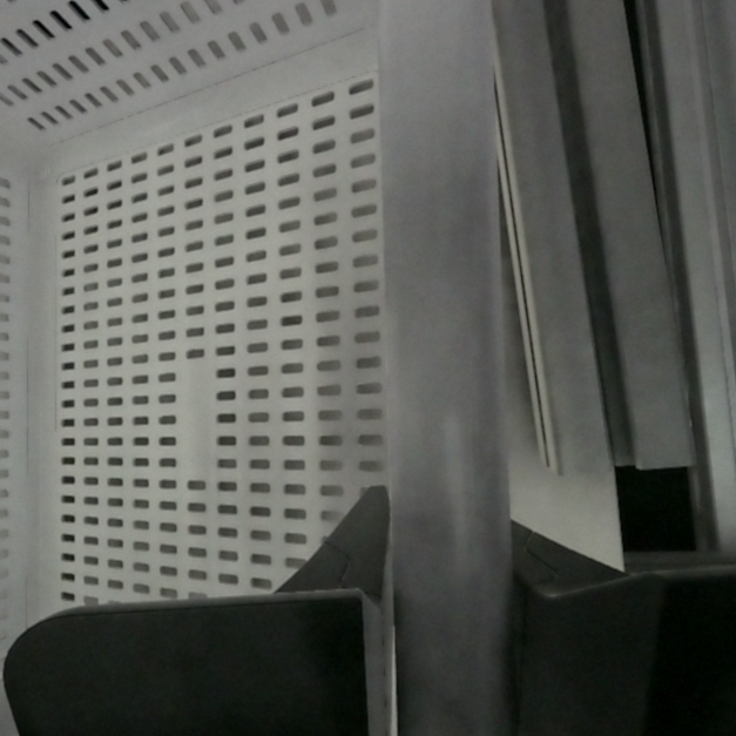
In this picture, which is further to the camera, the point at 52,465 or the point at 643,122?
the point at 643,122

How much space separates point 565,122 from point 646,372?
93mm

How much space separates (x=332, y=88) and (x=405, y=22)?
5.37 inches

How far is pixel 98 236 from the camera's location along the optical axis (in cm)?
22.5

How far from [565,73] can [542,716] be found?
7.63 inches

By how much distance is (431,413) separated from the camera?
0.191ft

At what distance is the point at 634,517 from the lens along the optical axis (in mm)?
240

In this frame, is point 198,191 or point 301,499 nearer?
point 301,499

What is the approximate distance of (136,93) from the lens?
201mm

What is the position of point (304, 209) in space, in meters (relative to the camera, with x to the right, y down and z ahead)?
(-0.025, -0.061, 0.184)

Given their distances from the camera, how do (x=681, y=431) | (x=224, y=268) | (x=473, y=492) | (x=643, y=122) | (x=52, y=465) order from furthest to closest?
1. (x=643, y=122)
2. (x=52, y=465)
3. (x=224, y=268)
4. (x=681, y=431)
5. (x=473, y=492)

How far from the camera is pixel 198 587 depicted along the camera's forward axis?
187 millimetres

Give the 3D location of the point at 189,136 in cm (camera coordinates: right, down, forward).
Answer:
(-7.9, -10.2, 20.9)

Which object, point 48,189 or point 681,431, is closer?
point 681,431

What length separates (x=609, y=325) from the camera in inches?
6.28

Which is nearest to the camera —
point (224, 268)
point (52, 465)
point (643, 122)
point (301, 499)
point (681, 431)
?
point (681, 431)

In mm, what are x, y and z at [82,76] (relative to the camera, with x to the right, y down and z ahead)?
(-118, -119, 194)

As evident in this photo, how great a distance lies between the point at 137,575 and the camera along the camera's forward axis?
200mm

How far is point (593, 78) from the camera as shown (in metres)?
0.157

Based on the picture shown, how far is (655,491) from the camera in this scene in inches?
9.41

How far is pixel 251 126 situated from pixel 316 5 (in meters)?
0.055

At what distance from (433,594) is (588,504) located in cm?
15.1

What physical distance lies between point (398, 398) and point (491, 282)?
19 millimetres
